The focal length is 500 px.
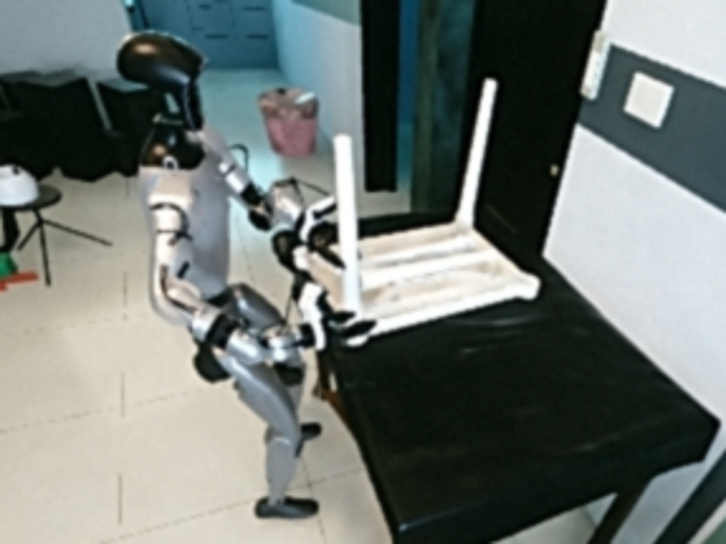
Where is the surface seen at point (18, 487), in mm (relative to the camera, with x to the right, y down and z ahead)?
(-1106, 756, 1741)

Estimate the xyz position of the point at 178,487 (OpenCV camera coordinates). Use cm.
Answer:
(-60.5, 76.9, 170.0)

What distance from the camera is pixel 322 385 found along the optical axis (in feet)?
6.462

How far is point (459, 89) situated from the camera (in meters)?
2.320

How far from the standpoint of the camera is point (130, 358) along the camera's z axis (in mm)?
2285

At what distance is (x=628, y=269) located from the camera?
1.261 metres

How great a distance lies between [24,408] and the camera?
205.1cm

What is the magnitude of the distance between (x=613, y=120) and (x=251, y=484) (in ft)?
5.174

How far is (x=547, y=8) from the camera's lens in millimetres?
1764

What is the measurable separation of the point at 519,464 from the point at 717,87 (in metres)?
0.856

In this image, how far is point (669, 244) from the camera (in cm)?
112.6

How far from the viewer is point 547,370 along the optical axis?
1.084 meters

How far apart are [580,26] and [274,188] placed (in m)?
1.105
